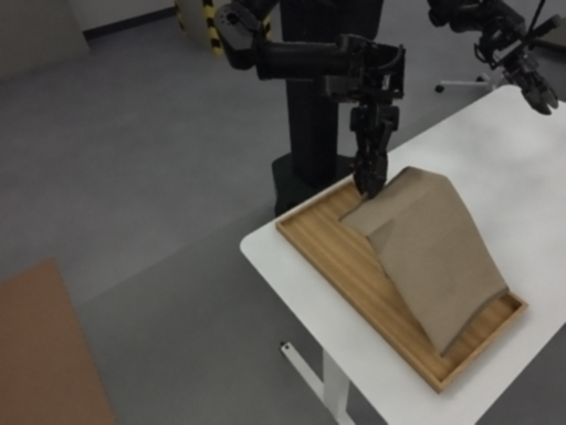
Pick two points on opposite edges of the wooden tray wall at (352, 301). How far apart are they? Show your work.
Physical span ≈ 48.5 cm
Endpoints: (275, 224), (437, 386)
Span in pixels = √((437 - 275)² + (386 - 224)²) = 229 px
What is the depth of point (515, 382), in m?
1.36
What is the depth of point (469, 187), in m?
0.97
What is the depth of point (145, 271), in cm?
184.4
